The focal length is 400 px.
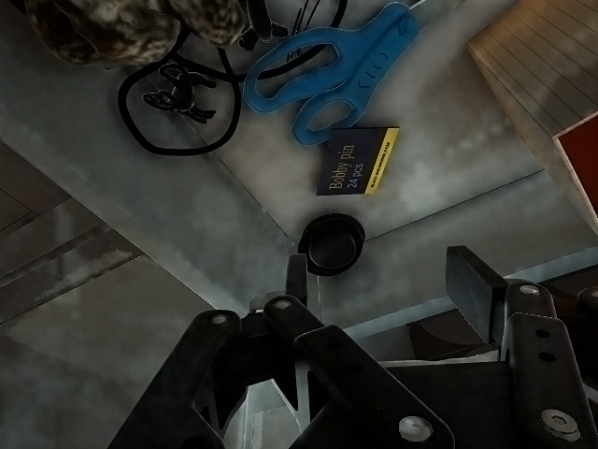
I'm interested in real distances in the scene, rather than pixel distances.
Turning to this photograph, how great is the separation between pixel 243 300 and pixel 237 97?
11.6cm

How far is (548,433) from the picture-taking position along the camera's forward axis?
68 mm

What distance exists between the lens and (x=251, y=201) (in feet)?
0.874

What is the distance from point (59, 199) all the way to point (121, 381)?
0.961m

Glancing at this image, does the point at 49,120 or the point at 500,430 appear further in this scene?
the point at 49,120

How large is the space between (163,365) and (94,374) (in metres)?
0.251

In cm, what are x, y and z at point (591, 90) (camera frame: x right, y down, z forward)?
(9.8, -4.5, 13.6)

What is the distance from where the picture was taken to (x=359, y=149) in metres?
0.235

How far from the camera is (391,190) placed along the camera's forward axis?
0.871ft

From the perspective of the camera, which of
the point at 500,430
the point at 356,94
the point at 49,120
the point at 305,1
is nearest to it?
the point at 500,430

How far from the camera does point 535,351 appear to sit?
0.291 feet

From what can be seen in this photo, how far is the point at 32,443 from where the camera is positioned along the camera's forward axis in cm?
29.0

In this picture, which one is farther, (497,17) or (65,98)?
(497,17)

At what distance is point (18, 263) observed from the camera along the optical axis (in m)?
0.570

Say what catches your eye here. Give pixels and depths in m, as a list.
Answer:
- hair tie (146, 144): 0.200 m

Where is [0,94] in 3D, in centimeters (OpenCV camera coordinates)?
(-11.1, -4.9, 15.1)

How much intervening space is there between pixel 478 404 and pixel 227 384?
67mm

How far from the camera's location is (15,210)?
1095mm
